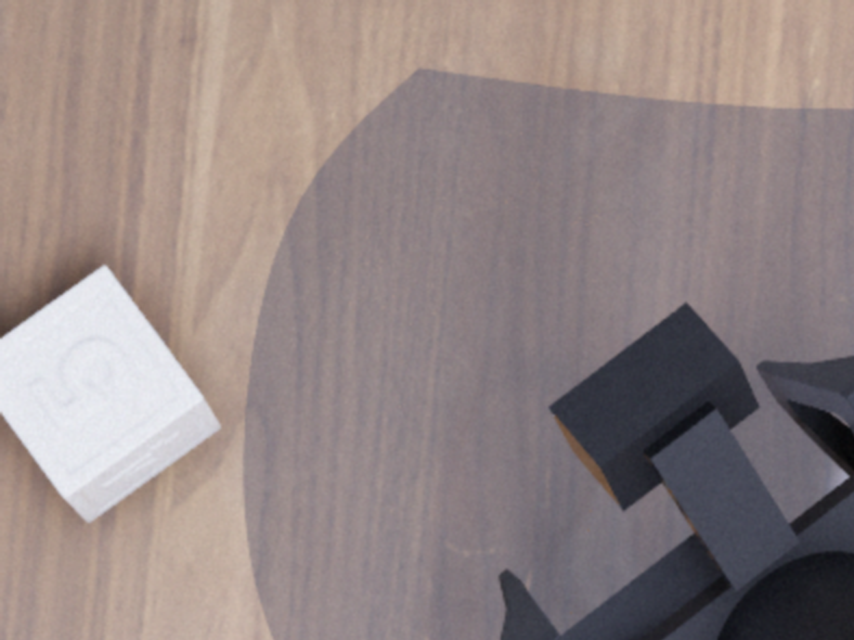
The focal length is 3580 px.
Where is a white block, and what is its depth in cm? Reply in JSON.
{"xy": [81, 350], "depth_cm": 106.2}
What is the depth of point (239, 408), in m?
1.113
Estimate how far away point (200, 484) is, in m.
1.109
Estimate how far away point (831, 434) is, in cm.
98.5
